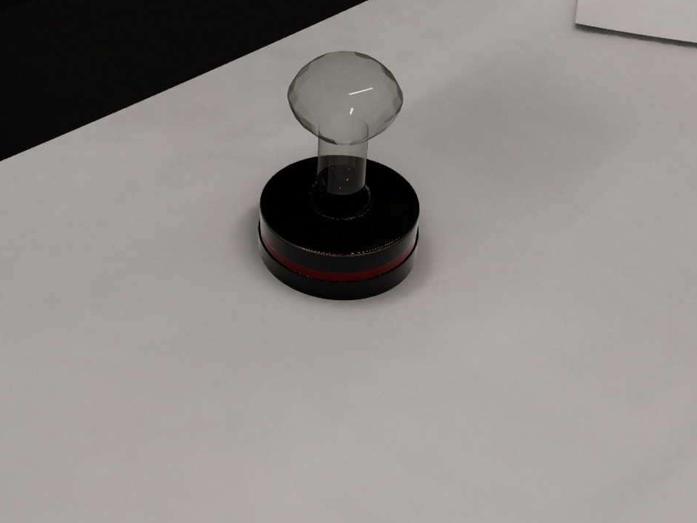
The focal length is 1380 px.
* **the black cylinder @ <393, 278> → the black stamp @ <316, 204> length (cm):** 3.5
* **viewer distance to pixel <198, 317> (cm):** 43.4
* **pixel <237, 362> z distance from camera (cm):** 42.0
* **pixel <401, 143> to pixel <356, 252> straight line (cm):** 8.9
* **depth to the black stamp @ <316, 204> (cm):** 44.5
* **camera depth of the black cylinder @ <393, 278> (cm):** 44.8
